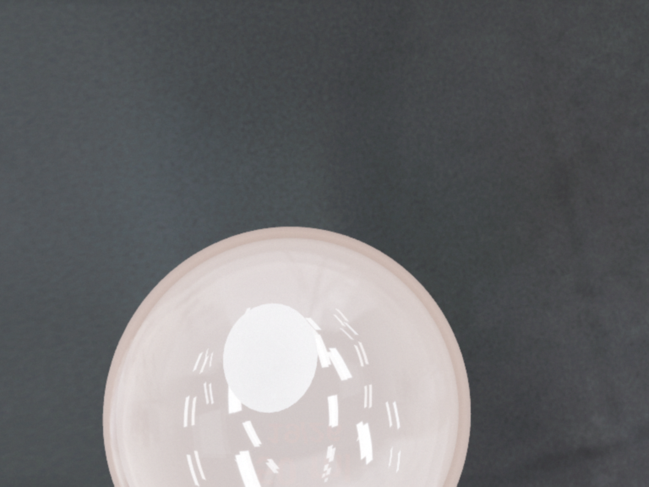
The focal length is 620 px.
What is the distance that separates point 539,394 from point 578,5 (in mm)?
110

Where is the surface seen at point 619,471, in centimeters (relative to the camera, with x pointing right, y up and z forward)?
(8.4, -6.5, 17.7)

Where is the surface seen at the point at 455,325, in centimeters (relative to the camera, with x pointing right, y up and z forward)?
(3.7, -2.3, 17.4)

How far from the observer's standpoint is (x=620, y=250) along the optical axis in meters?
0.176

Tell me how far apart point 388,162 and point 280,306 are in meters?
0.110

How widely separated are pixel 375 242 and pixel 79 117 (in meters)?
0.087

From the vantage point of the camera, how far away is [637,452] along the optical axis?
17.7 centimetres

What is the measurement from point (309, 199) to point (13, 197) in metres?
0.079

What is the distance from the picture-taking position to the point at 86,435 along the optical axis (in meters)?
0.170

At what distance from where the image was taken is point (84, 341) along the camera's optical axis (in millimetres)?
170

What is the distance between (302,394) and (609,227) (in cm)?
14.0

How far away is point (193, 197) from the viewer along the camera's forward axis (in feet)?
0.561

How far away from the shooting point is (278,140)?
0.172 m

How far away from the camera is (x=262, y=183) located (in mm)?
172

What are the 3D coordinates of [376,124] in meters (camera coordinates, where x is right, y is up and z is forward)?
(0.014, 0.033, 0.173)

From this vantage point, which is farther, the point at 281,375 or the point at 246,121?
the point at 246,121

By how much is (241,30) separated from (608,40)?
103mm

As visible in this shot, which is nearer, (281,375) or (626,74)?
(281,375)

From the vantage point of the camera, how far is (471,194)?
174mm

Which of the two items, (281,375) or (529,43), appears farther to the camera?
(529,43)

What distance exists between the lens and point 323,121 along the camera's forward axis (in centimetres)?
17.2
